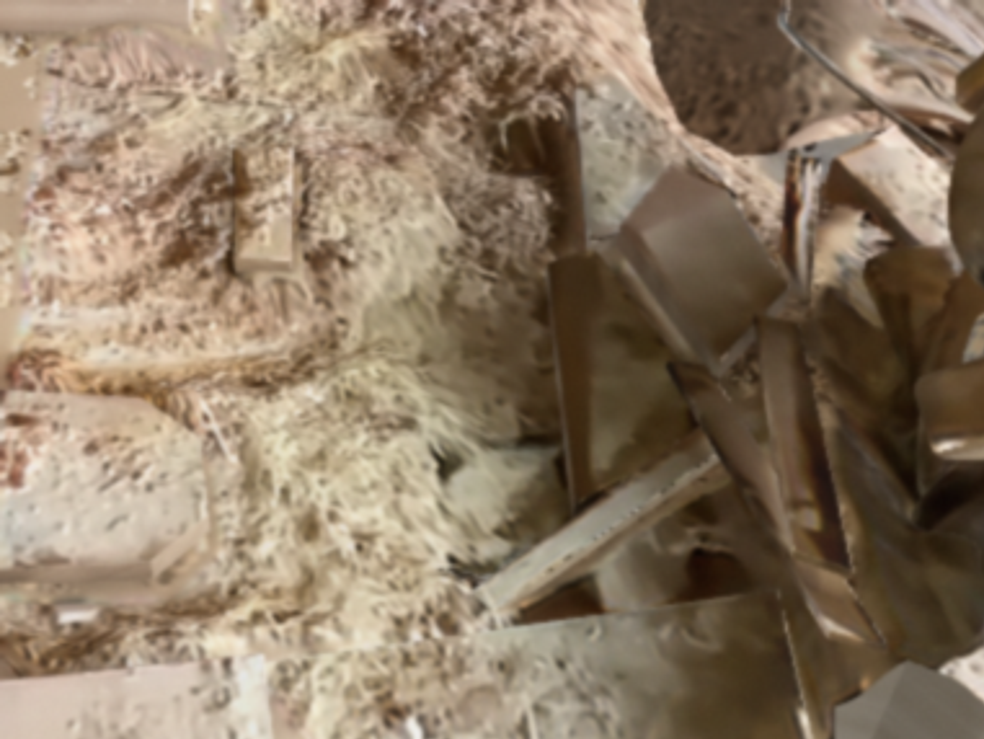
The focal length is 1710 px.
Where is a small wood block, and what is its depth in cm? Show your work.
Position in the image: (269, 166)
Edge pixels: (232, 206), (291, 206)
Apparent span = 291 - 232 = 59 px
Physical span: about 3.9 cm
Distance = focal length * physical span / apparent span = 1710 * 3.9 / 59 = 113.0 cm
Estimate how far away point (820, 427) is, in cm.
104.8
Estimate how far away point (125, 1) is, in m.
1.247
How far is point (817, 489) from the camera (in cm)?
100.5
